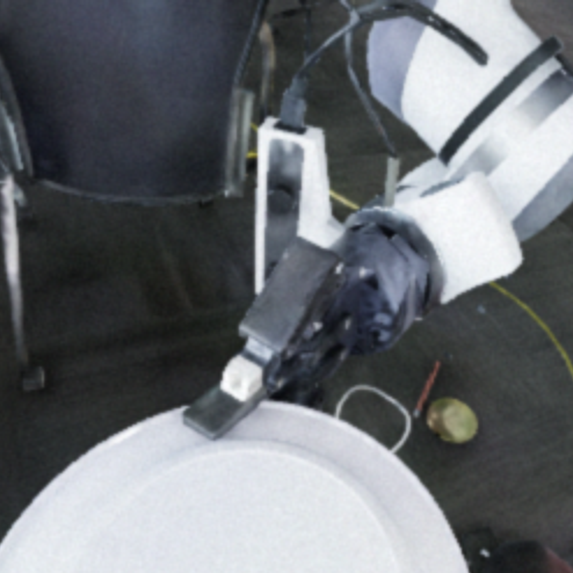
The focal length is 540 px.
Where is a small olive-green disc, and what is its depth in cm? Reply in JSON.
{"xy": [446, 416], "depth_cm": 130.1}
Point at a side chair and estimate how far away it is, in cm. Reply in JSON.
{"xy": [131, 80], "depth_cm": 76.6}
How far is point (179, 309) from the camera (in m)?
1.372
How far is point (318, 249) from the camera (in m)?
0.267
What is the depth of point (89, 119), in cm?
78.9
